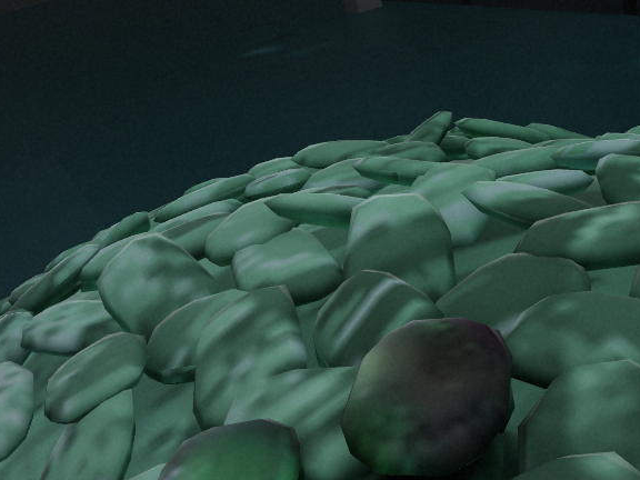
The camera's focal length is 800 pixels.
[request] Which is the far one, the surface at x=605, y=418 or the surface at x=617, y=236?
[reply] The surface at x=617, y=236
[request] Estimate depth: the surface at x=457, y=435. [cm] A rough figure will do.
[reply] 13 cm
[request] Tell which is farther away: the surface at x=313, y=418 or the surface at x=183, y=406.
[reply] The surface at x=183, y=406
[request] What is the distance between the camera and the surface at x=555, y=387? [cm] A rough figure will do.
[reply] 15 cm
